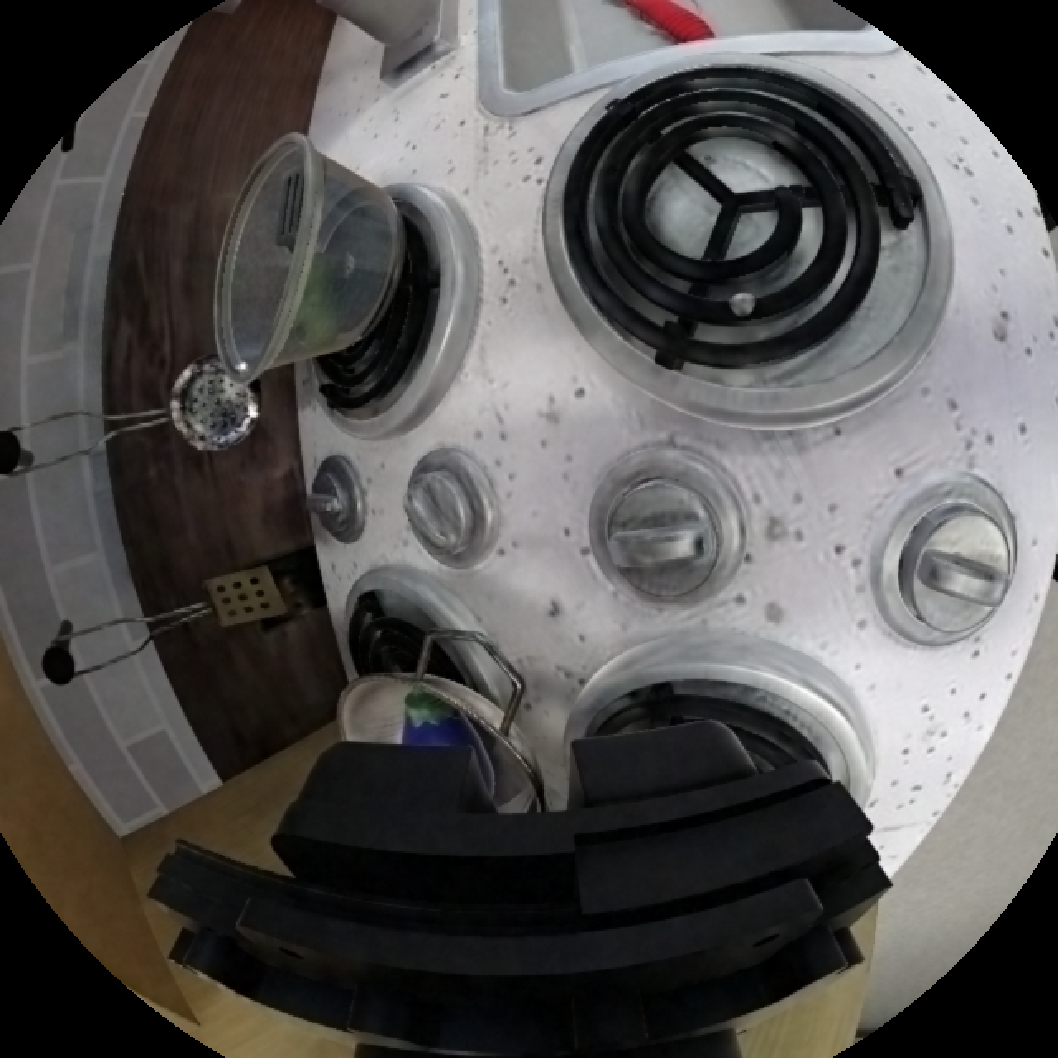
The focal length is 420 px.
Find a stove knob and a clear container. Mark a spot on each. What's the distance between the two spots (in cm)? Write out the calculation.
Stove knob: pixel (647, 526), depth ≈ 12.4 cm
Clear container: pixel (343, 247), depth ≈ 11.0 cm
Difference across the image ≈ 13.6 cm
Depth difference = 12.4 − 11.0 = 1.4 cm
Total distance = √(difference across the image² + depth difference²) = √(13.6² + 1.4²) = 13.7 cm
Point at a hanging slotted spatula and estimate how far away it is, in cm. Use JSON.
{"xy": [276, 602], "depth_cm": 19.2}
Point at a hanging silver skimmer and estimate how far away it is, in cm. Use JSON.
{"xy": [182, 419], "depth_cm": 14.6}
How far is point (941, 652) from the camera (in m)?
0.084
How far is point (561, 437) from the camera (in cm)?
14.6
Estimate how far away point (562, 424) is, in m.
0.145
